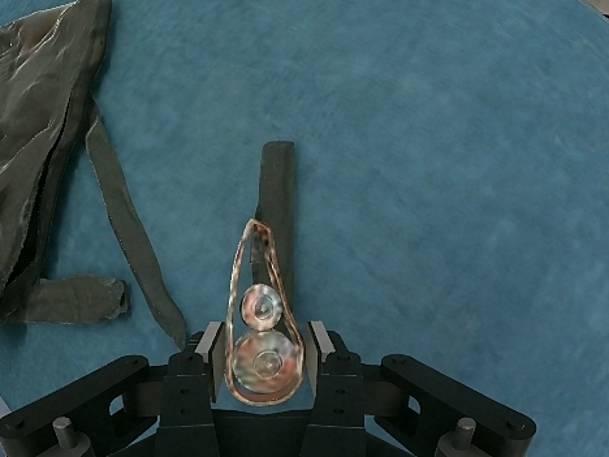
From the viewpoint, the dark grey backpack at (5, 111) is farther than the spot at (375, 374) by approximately 13.0 cm.
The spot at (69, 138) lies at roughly 23.3 cm from the camera.
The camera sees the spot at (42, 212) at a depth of 22.9 cm.
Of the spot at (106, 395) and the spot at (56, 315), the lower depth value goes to the spot at (106, 395).
